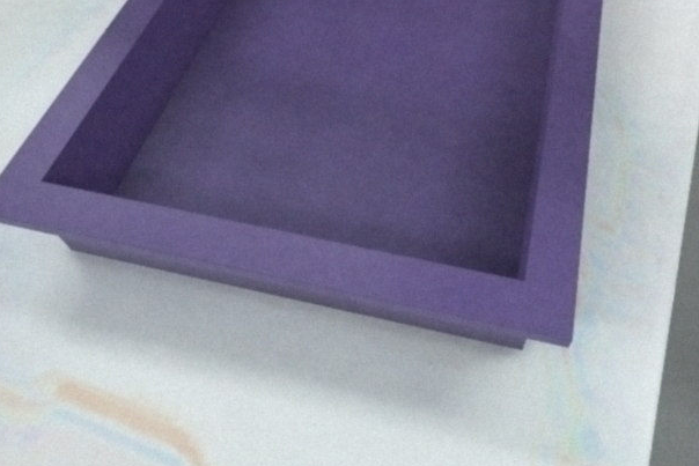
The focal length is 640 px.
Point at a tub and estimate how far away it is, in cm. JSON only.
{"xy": [333, 165], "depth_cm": 37.7}
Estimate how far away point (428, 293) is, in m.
0.271
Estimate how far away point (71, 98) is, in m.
0.338
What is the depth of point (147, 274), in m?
0.344
